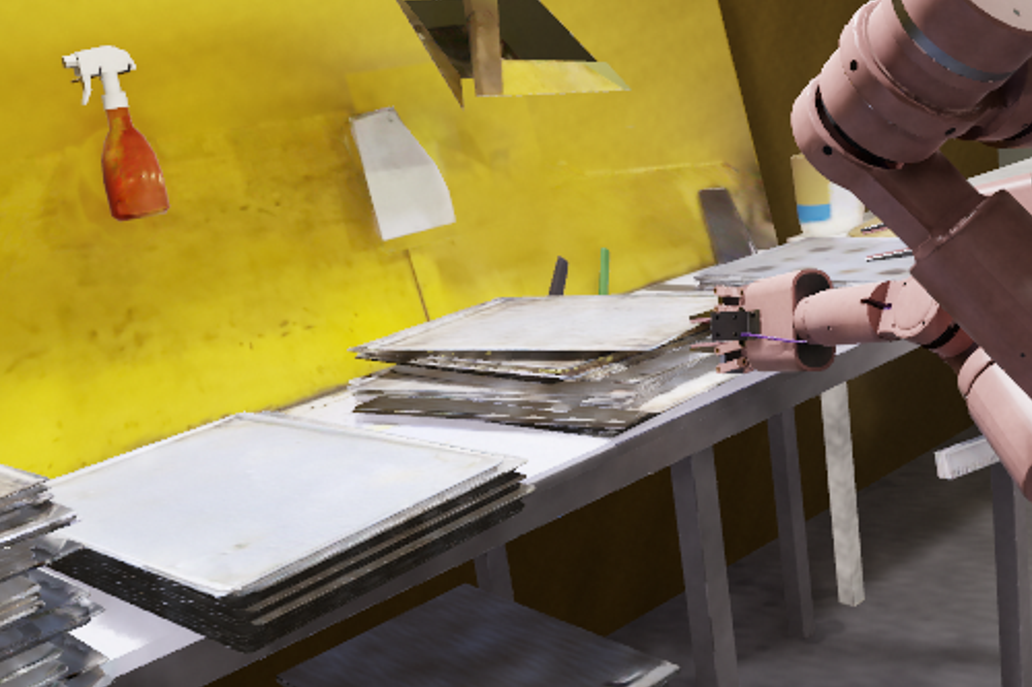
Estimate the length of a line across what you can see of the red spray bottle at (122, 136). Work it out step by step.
Actual span ≈ 21.5 cm
Endpoints: (93, 47), (148, 216)
Span in the image = √((148 - 93)² + (216 - 47)²) = 178 px
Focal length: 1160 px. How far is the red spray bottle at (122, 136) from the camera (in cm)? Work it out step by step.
Distance from the camera = focal length · actual span / span in the image = 1160 · 21.5 / 178 = 140.1 cm
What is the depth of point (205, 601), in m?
0.956
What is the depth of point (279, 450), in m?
1.242
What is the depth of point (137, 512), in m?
1.109
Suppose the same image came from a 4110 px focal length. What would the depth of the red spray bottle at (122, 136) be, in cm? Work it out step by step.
Distance from the camera = focal length · actual span / span in the image = 4110 · 21.5 / 178 = 496.4 cm
